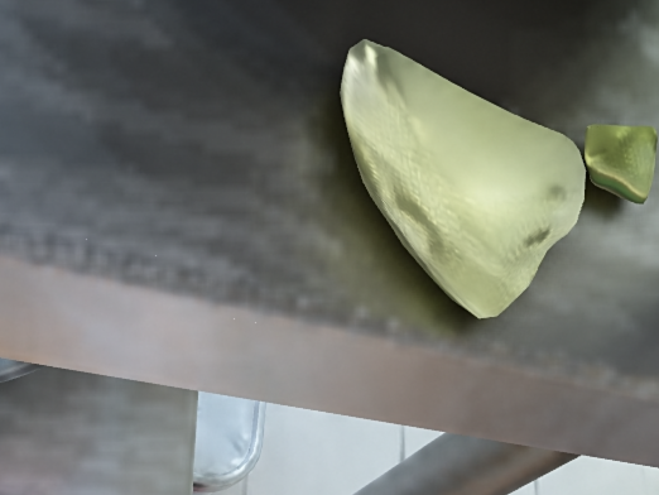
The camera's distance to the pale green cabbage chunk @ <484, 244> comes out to 0.141 m.
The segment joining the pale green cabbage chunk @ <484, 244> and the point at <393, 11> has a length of 0.058 m.
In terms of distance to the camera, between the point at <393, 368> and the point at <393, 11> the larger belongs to the point at <393, 11>.
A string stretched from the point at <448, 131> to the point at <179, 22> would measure 0.045 m.
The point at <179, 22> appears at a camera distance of 0.152 m.
